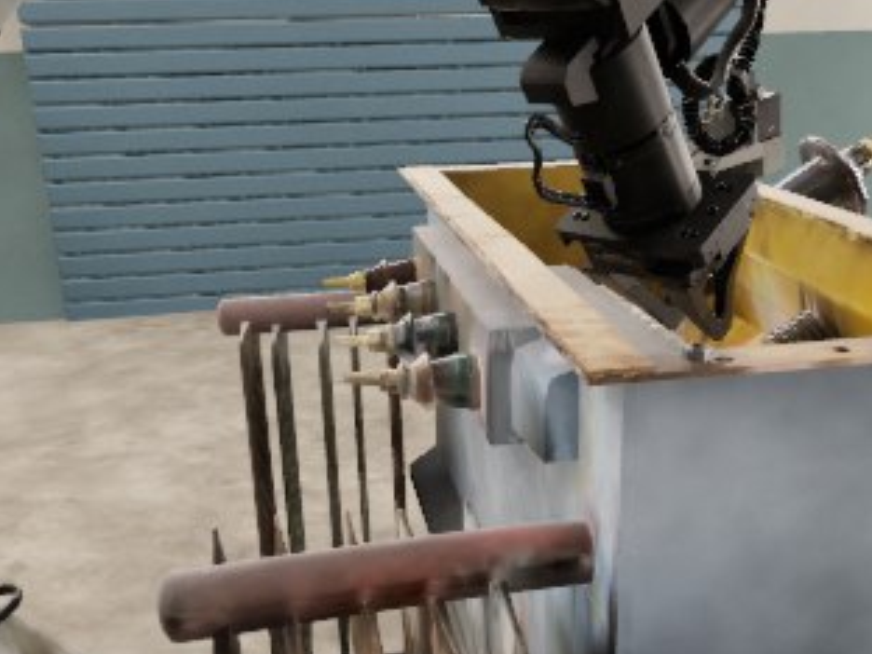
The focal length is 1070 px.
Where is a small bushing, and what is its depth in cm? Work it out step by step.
Position in the image: (442, 389)
Opposite edges: (343, 381), (480, 381)
Span in the image = 480 − 343 = 137 px
Real span ≈ 11.7 cm
Depth = focal length × real span / span in the image = 1070 × 11.7 / 137 = 91.4 cm
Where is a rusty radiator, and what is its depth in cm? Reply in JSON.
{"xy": [199, 593], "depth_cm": 72.5}
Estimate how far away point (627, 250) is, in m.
0.59
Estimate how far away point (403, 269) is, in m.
1.26
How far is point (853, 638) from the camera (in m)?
0.79
